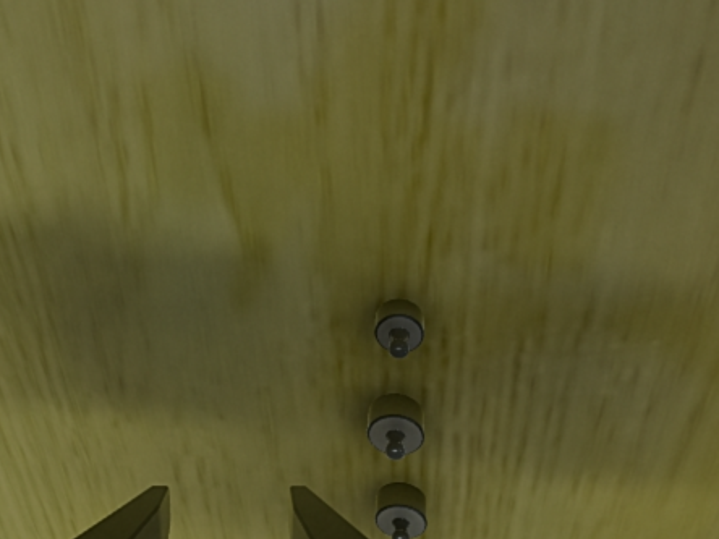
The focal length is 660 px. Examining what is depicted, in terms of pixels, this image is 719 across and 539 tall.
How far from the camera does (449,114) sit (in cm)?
13.8

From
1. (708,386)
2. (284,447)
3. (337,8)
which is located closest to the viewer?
(337,8)

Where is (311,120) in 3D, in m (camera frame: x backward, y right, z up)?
(-0.140, -0.010, 0.032)

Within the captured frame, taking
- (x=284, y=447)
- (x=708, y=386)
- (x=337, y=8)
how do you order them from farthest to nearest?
1. (x=284, y=447)
2. (x=708, y=386)
3. (x=337, y=8)

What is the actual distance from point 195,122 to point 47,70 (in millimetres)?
35

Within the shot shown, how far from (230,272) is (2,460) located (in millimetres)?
118

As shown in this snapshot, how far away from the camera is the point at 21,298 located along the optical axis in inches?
6.72

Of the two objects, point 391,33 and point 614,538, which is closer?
point 391,33

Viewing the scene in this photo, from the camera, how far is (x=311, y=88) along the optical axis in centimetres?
13.6

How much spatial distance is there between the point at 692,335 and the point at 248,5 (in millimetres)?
122

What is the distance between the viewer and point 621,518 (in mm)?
198

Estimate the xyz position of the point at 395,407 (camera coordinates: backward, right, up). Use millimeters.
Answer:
(-174, 9, -35)

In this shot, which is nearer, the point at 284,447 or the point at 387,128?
the point at 387,128

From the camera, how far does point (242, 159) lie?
0.14 metres

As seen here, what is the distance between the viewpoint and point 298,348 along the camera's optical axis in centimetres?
17.3

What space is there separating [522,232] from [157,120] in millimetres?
84

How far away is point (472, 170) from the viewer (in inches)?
5.67

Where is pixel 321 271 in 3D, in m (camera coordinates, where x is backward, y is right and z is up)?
(-0.160, -0.010, 0.000)

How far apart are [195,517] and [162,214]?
0.373 ft

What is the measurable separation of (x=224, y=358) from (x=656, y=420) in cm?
11.0

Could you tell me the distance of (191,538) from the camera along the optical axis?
221 millimetres

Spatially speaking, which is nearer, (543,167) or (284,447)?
(543,167)

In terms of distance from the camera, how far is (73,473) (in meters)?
0.21
